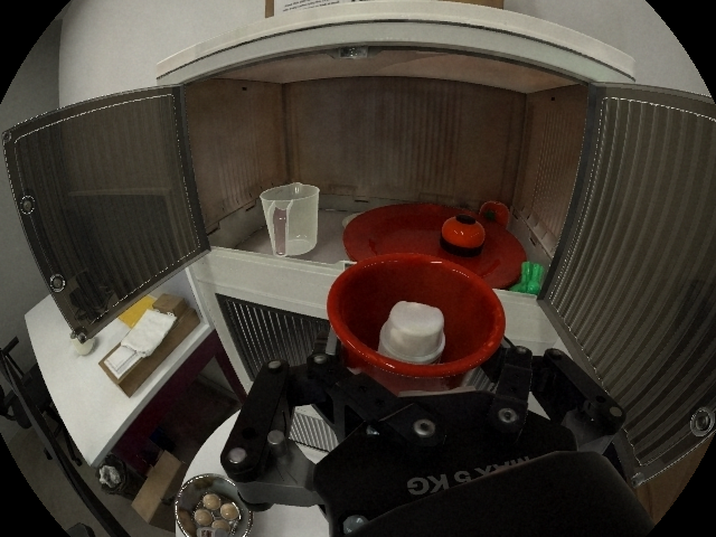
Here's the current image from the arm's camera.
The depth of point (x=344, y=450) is 6 centimeters.
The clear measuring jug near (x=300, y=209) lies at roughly 33 centimeters from the camera.
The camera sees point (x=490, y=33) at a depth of 12 centimeters.
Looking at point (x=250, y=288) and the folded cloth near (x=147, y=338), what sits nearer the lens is point (x=250, y=288).
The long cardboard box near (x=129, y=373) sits 63 centimeters from the camera.
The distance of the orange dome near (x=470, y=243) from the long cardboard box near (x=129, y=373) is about 104 centimeters.
